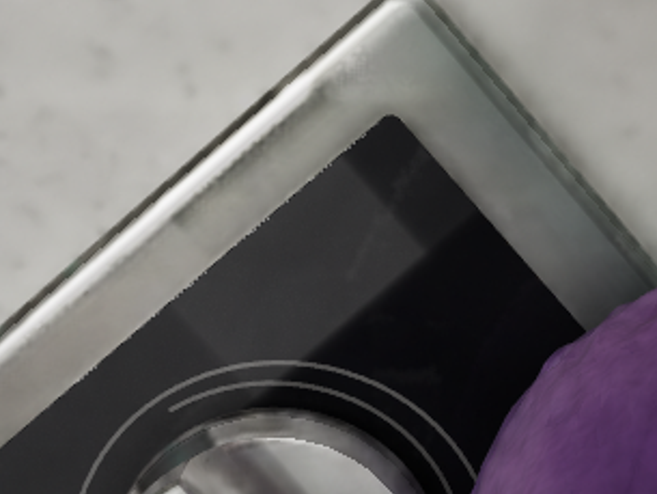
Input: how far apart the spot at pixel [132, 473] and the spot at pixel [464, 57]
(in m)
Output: 0.067 metres
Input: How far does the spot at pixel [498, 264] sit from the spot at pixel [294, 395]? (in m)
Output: 0.031 metres
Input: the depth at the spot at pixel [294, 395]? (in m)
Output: 0.197 metres
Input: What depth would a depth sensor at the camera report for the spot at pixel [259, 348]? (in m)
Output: 0.196 metres
